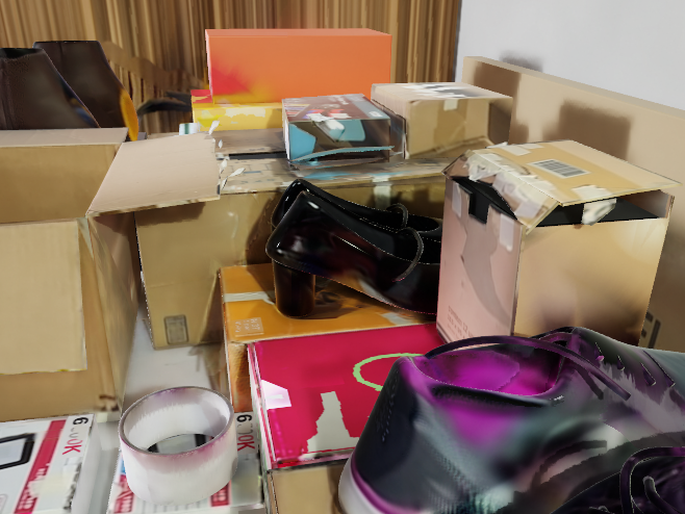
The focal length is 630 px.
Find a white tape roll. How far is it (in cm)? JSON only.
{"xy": [160, 418], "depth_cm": 48.2}
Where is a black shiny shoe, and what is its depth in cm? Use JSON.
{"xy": [397, 276], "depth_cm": 53.0}
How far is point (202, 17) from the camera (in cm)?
122.9
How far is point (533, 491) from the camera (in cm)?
28.9
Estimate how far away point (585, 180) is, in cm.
38.8
